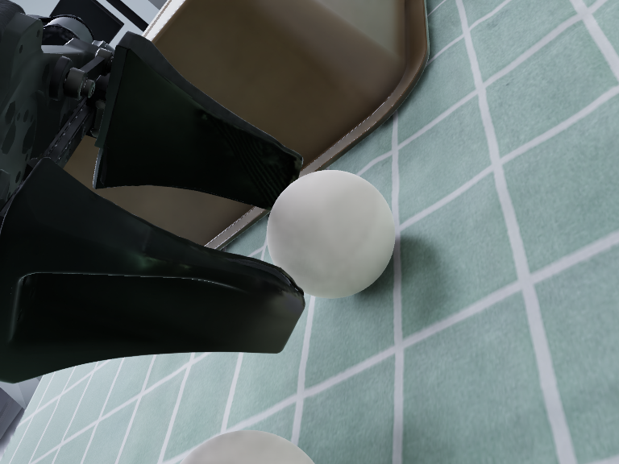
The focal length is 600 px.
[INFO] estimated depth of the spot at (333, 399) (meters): 0.171
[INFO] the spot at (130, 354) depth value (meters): 0.149
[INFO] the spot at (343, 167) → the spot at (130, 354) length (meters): 0.138
